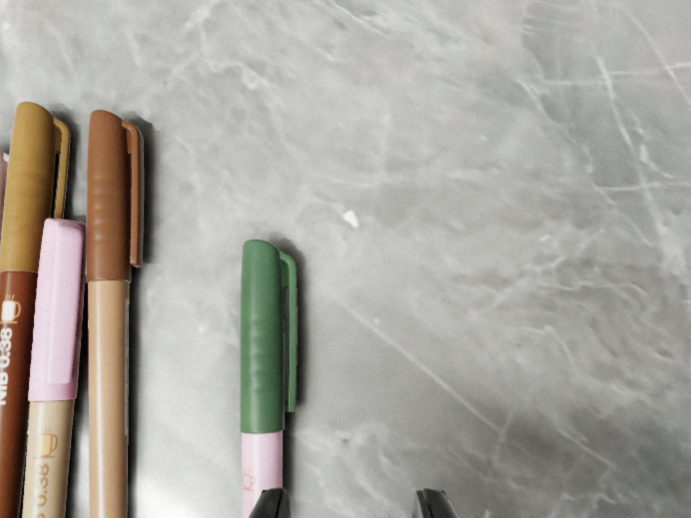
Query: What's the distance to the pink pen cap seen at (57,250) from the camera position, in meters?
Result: 0.158 m.
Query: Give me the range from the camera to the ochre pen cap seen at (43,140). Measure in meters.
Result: 0.172 m.
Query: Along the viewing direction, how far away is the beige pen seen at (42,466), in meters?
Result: 0.151 m.
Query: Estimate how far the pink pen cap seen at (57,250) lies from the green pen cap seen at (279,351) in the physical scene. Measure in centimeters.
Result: 7.5 cm.
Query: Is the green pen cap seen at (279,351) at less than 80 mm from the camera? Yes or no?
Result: No.
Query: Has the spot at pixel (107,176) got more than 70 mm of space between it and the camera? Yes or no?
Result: Yes.
